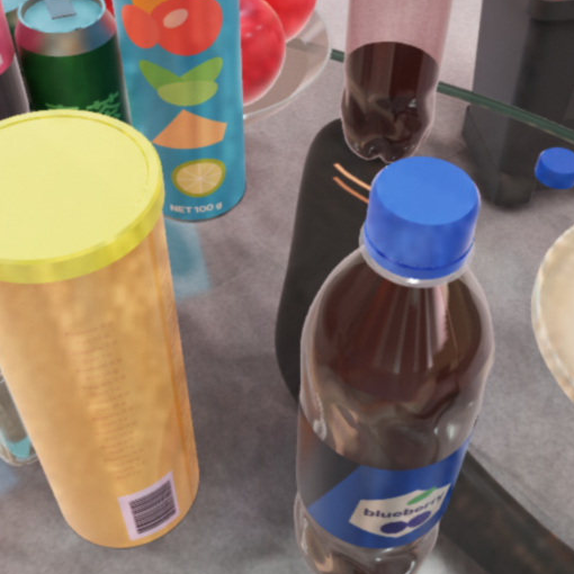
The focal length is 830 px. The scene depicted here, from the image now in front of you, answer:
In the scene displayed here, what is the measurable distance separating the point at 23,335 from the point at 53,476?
0.105 m

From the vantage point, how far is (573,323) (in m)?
0.473

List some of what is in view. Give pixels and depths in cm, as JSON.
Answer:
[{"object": "dark drink bottle", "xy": [376, 368], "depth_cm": 24.3}, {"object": "blue bottle cap", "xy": [561, 171], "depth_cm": 54.6}, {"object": "plastic bottle", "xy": [389, 16], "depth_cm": 47.4}, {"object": "orange chips can", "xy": [92, 350], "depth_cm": 27.4}]

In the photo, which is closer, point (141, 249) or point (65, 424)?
point (141, 249)

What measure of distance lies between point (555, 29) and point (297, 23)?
38.6 cm

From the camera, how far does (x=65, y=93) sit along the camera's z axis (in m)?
0.479

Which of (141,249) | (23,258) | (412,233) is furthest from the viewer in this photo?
(141,249)

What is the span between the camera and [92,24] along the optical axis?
0.461 meters

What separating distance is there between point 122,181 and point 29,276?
0.042 metres

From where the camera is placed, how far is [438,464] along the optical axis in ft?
0.908

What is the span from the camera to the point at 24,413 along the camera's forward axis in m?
0.316

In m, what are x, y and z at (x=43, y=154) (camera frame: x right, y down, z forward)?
(-0.078, -0.042, 0.267)

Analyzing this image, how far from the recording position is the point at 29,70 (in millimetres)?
475

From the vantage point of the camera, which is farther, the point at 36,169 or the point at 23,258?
the point at 36,169

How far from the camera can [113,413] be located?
0.304m

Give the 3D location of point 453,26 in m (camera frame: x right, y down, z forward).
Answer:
(0.283, -0.445, 1.396)

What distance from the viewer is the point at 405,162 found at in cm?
22.8
